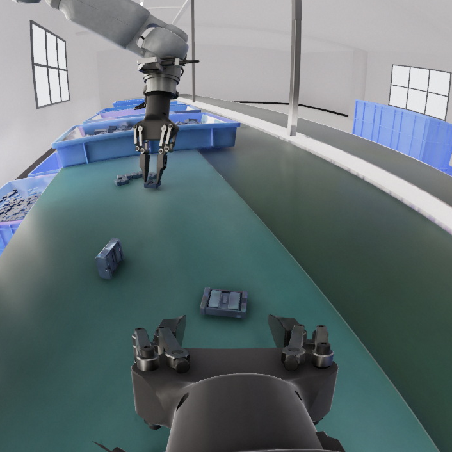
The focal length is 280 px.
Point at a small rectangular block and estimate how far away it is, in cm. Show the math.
Pixel: (228, 299)
Endpoints: (210, 298), (239, 301)
Size in pixels = sqrt((239 - 210)^2 + (301 - 298)^2) = 29 px
True size: about 2.9 cm
Distance from the camera = focal length * true size / size in pixels = 280 * 2.9 / 29 = 28.0 cm
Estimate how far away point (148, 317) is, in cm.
26.7
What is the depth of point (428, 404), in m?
0.170
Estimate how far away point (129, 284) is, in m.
0.310
